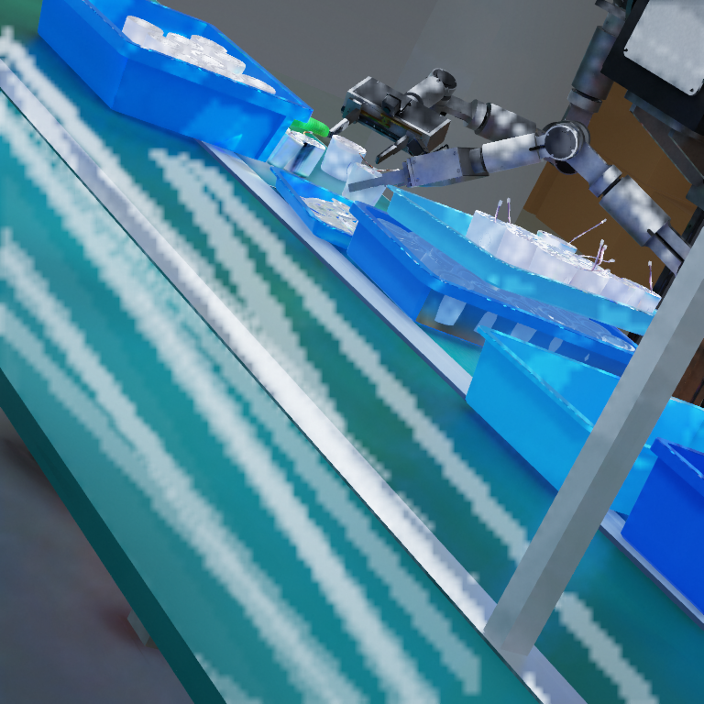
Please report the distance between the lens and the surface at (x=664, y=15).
Approximately 11.7 ft.
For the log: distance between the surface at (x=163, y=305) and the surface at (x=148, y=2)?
Approximately 4.4 ft.
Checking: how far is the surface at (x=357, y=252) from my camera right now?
Approximately 9.8 ft.
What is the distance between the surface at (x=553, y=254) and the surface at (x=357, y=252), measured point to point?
Approximately 0.9 ft.
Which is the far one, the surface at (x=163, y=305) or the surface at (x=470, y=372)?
The surface at (x=470, y=372).
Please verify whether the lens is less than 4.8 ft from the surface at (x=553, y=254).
No.
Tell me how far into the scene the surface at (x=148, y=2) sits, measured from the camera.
Approximately 11.8 ft.
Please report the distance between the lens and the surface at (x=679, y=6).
Approximately 11.6 ft.
